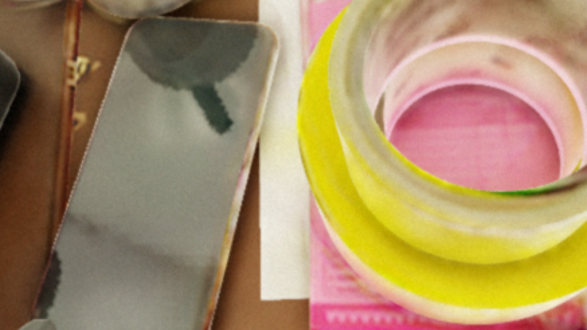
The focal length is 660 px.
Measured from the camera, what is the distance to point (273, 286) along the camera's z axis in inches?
10.84

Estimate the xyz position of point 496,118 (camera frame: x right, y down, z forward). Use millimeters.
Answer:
(86, -20, 282)

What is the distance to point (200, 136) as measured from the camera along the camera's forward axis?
29.5cm

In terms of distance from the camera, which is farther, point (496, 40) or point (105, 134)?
point (105, 134)

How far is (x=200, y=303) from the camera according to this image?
269mm

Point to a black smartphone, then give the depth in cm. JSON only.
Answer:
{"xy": [120, 223], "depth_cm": 28.7}

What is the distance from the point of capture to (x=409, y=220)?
0.191m

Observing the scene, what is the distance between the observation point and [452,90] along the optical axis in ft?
0.949

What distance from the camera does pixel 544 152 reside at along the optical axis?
0.898ft

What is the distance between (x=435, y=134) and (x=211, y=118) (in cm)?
9.9

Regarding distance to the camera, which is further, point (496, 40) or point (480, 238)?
point (496, 40)

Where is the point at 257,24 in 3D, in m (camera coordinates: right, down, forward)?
(-0.017, -0.065, 0.311)

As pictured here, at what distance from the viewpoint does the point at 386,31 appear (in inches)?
8.17

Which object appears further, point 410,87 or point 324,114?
point 410,87

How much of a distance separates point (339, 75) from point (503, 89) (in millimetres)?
122

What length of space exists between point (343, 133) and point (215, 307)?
0.401 ft

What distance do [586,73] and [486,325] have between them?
101mm

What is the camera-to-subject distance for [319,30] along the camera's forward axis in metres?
0.310
